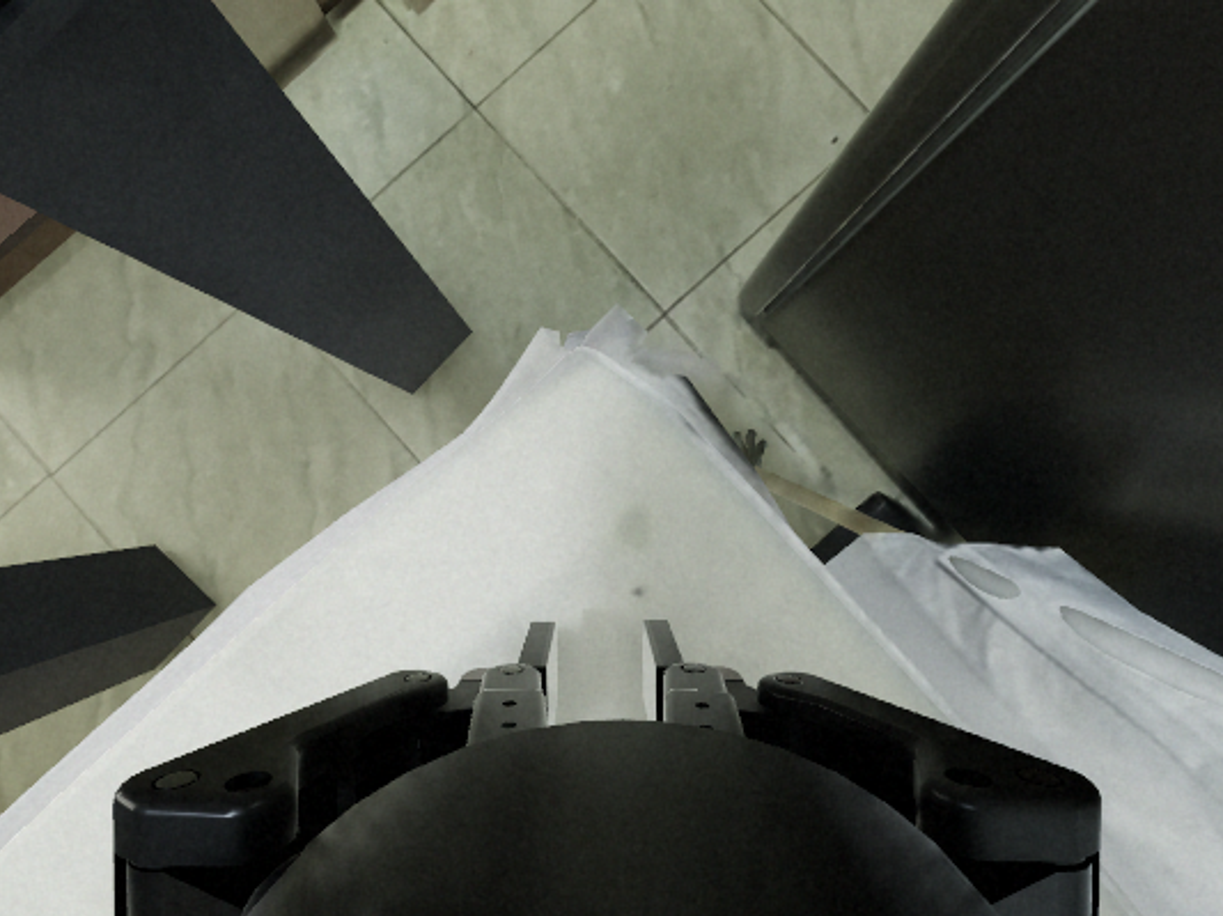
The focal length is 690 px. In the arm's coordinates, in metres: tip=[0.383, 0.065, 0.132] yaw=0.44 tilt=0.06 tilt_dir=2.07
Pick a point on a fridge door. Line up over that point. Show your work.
Fridge door: at (976, 44)
Going straight down, the gripper lands at: (598, 632)
Gap right in the picture ~ 0.209 m
Gap up in the picture ~ 0.289 m
Picture right, in the arm's axes = (cos(yaw), sin(yaw)) = (cos(0.44), sin(0.44)) = (0.905, 0.426)
Picture up, in the arm's axes = (-sin(yaw), cos(yaw)) = (-0.426, 0.905)
Move = gap right * picture right + gap up * picture up = 0.209 * (0.905, 0.426) + 0.289 * (-0.426, 0.905) = (0.066, 0.351) m
New position = tip + move = (0.383, 0.065) + (0.066, 0.351) = (0.449, 0.416) m
Distance to move = sqrt(0.066**2 + 0.351**2) = 0.357 m
Lined up before the move (within 0.02 m)? 0.357 >= 0.02, so no
